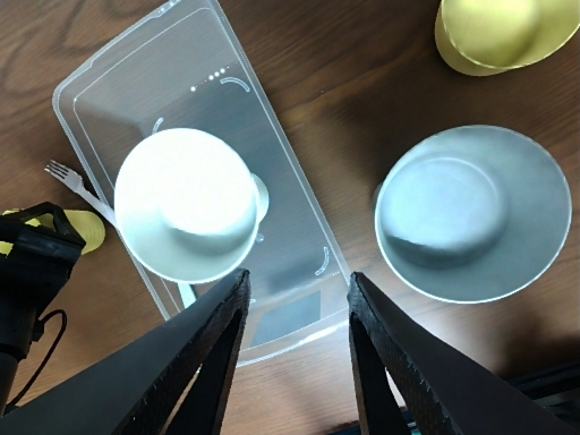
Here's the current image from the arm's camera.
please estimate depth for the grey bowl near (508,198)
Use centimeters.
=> 19.5 centimeters
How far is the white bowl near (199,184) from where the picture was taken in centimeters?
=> 23.4 centimeters
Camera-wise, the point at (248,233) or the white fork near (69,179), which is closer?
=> the point at (248,233)
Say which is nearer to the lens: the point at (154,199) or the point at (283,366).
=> the point at (154,199)
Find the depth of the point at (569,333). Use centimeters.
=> 28.9 centimeters
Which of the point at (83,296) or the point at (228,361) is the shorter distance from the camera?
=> the point at (228,361)
